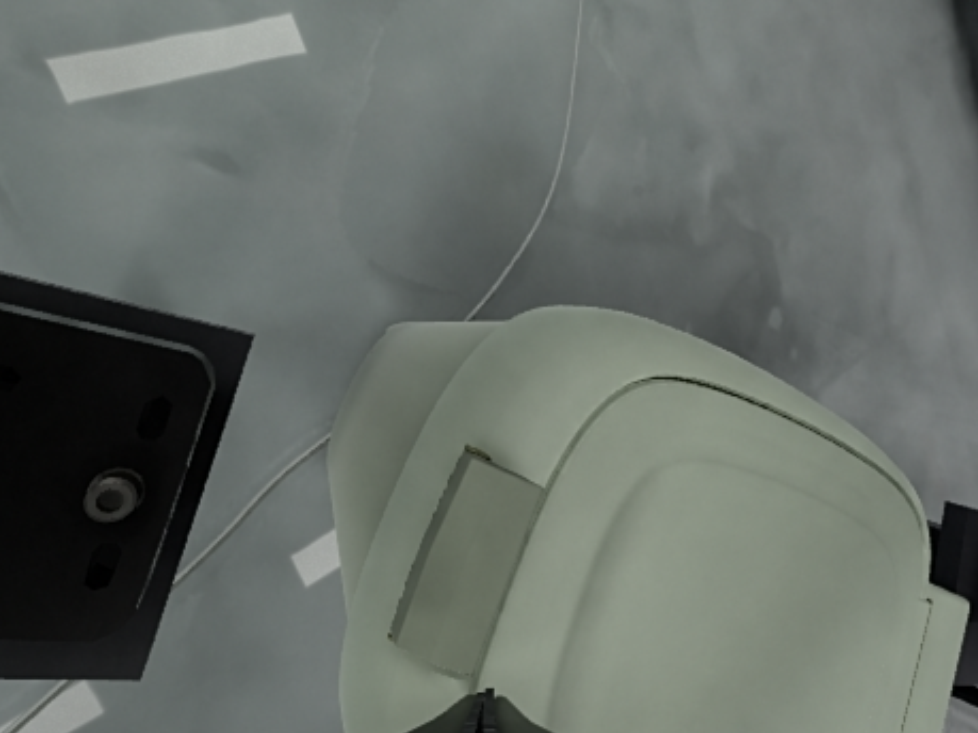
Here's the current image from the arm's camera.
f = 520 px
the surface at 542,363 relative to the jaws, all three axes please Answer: 2.0 cm to the right; 9.5 cm up; 4.3 cm forward
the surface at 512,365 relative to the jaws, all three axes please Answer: 0.9 cm to the right; 9.4 cm up; 4.9 cm forward
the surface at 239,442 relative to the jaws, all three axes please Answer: 24.8 cm to the left; 1.7 cm up; 36.7 cm forward
